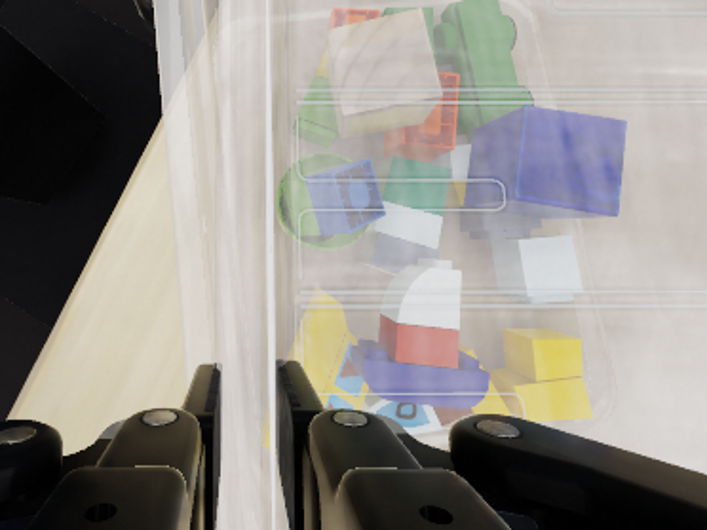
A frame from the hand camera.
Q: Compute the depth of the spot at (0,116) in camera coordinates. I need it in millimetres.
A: 536 mm.
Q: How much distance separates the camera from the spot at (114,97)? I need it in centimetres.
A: 86.4 cm.
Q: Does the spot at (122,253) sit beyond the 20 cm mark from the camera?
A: Yes.
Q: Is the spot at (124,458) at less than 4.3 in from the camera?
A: Yes.
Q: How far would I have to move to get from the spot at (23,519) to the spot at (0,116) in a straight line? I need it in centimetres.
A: 77.8 cm.
